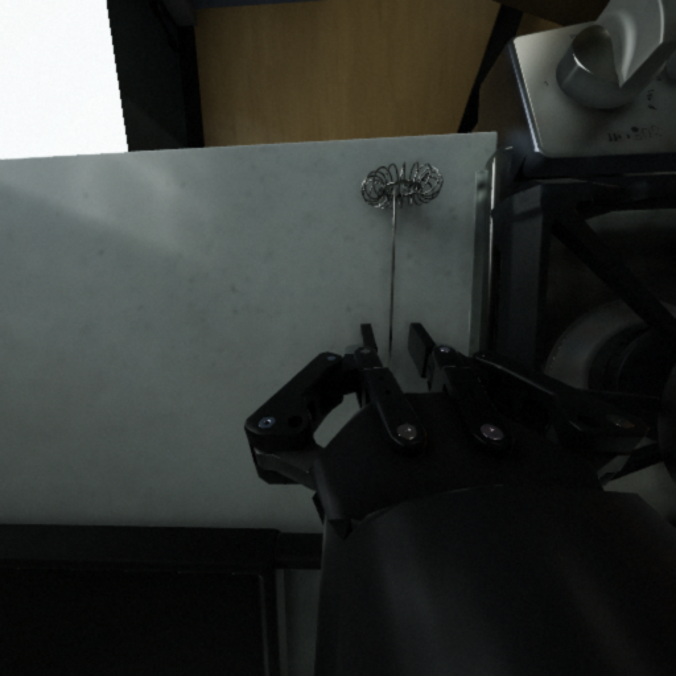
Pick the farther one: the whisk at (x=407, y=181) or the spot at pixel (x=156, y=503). The spot at pixel (x=156, y=503) is further away.
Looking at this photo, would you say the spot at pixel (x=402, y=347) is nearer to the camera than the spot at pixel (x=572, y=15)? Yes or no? yes
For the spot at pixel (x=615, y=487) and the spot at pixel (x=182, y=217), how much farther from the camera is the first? Estimated 4.8 cm.
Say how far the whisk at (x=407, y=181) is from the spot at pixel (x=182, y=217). Just about 16.5 cm.
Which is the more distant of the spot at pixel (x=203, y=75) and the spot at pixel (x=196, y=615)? It would be the spot at pixel (x=203, y=75).
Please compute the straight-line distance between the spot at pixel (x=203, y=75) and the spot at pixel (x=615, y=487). Approximately 165.9 cm.
